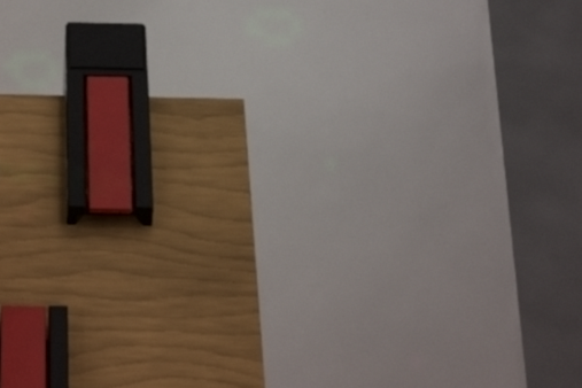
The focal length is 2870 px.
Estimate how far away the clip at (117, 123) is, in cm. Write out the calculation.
Actual size ≈ 1.6 cm
Edges: (66, 125), (150, 122)
Apparent size = √((150 - 66)² + (125 - 122)²) = 84 px
Distance from the camera = focal length · actual size / apparent size = 2870 · 1.6 / 84 = 54.7 cm
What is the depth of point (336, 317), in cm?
63.8
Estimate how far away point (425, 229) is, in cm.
65.9
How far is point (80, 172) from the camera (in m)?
0.536
